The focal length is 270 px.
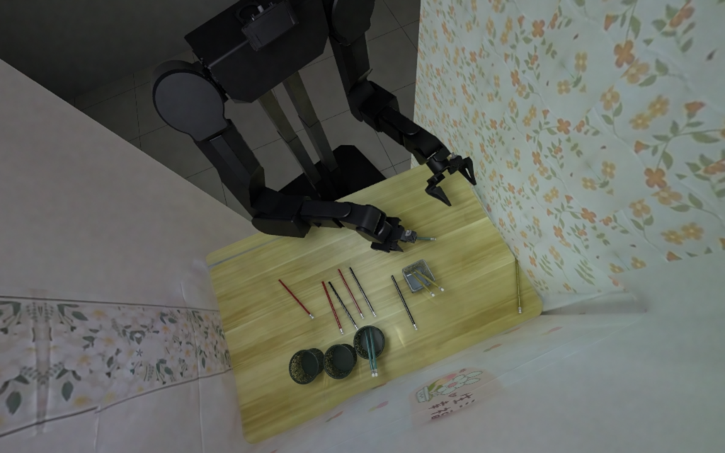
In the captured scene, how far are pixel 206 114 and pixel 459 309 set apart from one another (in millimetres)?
843

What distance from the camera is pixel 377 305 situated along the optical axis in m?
0.887

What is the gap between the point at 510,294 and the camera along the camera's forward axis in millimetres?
844

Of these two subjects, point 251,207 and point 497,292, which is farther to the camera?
point 497,292

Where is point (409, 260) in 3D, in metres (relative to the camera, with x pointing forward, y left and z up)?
(0.919, -0.159, -0.116)

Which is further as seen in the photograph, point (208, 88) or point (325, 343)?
point (325, 343)

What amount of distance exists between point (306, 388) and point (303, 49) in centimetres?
91.6

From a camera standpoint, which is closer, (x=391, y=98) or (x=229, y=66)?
(x=229, y=66)

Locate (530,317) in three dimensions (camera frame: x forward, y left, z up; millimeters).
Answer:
(816, -504, -273)

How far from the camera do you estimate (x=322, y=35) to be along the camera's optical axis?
596 millimetres

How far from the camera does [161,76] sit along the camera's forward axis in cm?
48.9

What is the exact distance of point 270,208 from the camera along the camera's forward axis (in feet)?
2.587

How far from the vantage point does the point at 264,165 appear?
203.4 centimetres

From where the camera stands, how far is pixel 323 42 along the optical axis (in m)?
0.611

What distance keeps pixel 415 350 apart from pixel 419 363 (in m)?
0.038

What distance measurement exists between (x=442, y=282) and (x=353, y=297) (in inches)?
11.51

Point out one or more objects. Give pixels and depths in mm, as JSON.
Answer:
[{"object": "round mesh holder", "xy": [311, 359], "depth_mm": 859}]

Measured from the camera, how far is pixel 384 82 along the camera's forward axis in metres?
2.137
